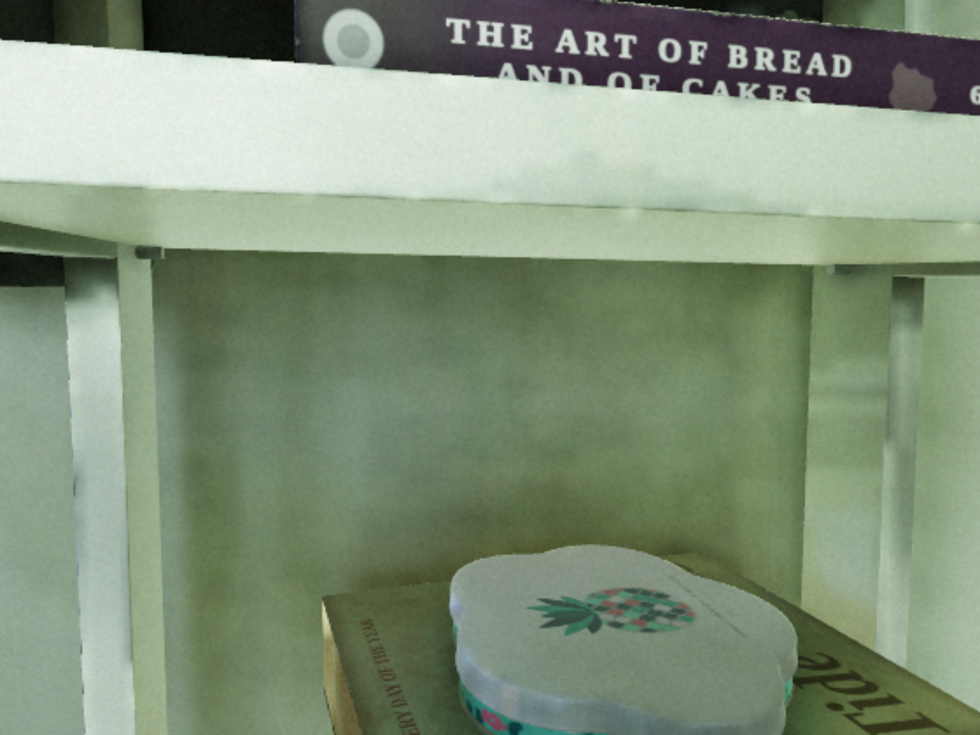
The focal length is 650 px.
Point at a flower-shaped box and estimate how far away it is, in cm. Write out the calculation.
Position in the image: (518, 637)
Opposite edges: (450, 610), (789, 680)
Size in pixels = √((789 - 450)² + (680 - 610)²) = 346 px
True size ≈ 10.3 cm
Distance from the camera = focal length × true size / size in pixels = 650 × 10.3 / 346 = 19.3 cm
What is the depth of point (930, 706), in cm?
20.3
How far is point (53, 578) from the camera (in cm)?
31.3
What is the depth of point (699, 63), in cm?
11.4
